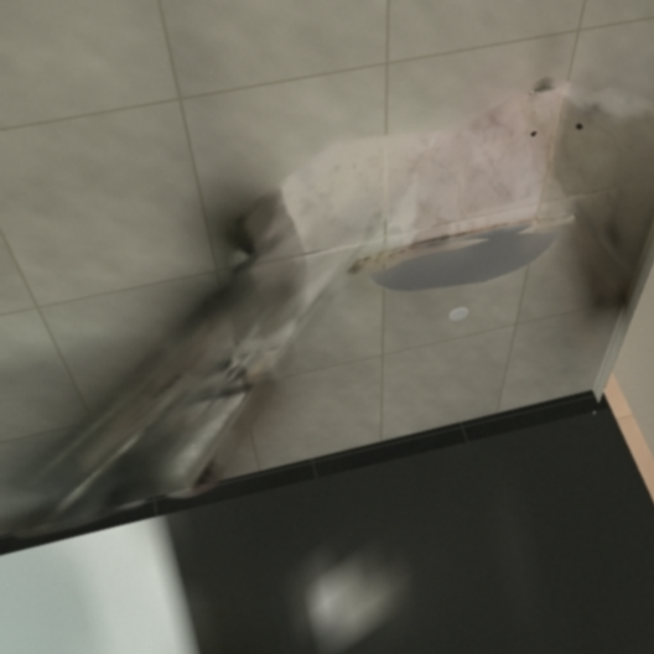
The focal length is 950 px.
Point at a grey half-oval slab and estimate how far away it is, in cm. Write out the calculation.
Position in the image: (468, 259)
Edge pixels: (370, 279), (554, 242)
Apparent span = √((554 − 370)² + (279 − 242)²) = 188 px
True span ≈ 38.4 cm
Distance from the camera = focal length × true span / apparent span = 950 × 38.4 / 188 = 194.0 cm
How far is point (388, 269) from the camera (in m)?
1.847
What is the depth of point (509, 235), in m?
1.871
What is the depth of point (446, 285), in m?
1.943
